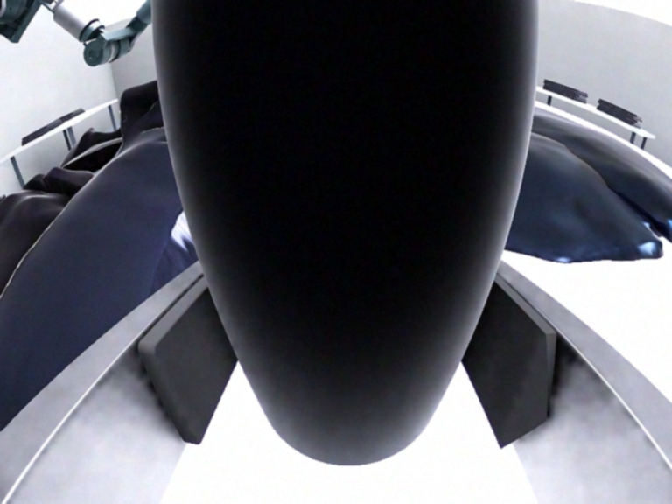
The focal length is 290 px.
Looking at this photo, is the folded garment located at [656, 206] or the spot at pixel [314, 422] farther from where the picture was taken? The folded garment located at [656, 206]
In three-dimensional space, how far apart are the folded garment located at [656, 206] and the spot at pixel [314, 422]? 484 mm
The spot at pixel [148, 460] — depth? 29 mm
